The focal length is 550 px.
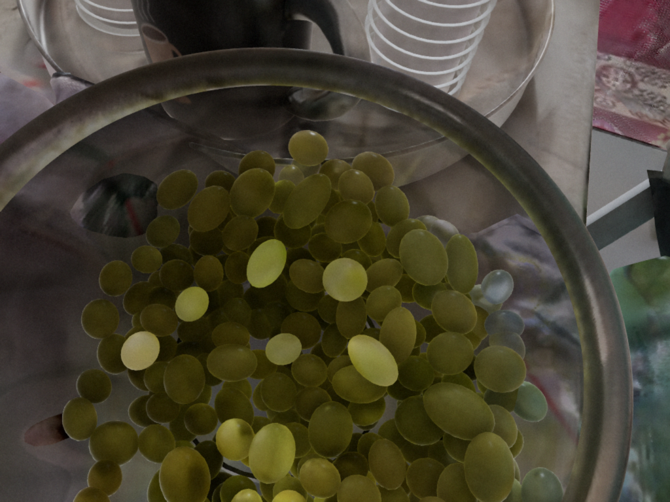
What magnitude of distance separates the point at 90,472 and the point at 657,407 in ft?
1.35

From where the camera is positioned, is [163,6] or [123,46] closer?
[163,6]

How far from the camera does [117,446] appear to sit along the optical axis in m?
0.21

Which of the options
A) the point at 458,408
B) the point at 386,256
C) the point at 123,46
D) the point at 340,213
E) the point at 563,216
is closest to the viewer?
the point at 458,408

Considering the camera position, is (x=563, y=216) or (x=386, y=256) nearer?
(x=563, y=216)

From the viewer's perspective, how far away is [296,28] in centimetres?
29.5

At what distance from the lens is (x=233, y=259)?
270 mm

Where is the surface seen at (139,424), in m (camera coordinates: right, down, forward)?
(-0.086, 0.076, 0.241)

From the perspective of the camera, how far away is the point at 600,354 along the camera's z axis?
0.667 ft

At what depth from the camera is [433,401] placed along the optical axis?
21.3 centimetres

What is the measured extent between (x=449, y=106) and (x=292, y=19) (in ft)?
0.32

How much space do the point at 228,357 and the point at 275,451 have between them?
0.05 m

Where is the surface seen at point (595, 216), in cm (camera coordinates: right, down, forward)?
(31.9, -4.2, 67.4)

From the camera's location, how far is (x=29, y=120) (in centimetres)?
31.7

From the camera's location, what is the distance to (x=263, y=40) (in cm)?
28.3

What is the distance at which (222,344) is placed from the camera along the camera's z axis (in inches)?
10.02

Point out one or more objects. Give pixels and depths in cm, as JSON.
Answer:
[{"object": "green grape", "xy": [186, 304], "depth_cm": 25.1}]

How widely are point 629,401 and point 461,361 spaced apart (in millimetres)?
60
